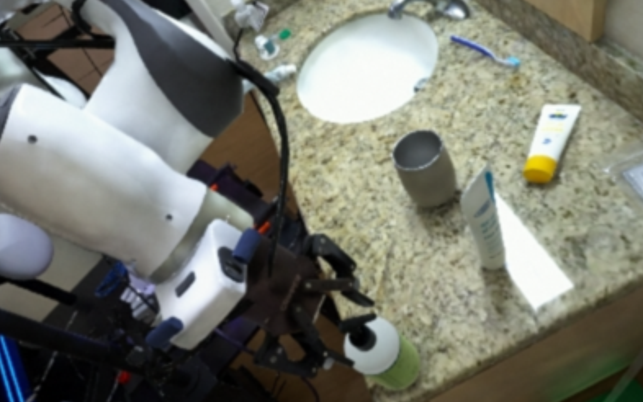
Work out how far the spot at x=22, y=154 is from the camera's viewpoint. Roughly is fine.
27 centimetres from the camera.
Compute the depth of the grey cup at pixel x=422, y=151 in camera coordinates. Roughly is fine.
Roughly 67 centimetres.
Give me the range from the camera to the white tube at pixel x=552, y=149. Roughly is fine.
The white tube at pixel x=552, y=149 sits about 60 centimetres away.
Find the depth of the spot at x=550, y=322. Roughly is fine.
It's roughly 49 centimetres from the lens.
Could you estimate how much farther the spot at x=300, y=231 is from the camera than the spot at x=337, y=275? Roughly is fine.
Approximately 47 centimetres.
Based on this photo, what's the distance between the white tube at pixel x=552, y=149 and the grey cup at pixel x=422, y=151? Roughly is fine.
About 20 centimetres, straight-line.
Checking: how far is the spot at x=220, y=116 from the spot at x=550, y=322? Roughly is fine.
Just about 46 centimetres.
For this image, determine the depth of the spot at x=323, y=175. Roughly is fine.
It's about 84 centimetres away.
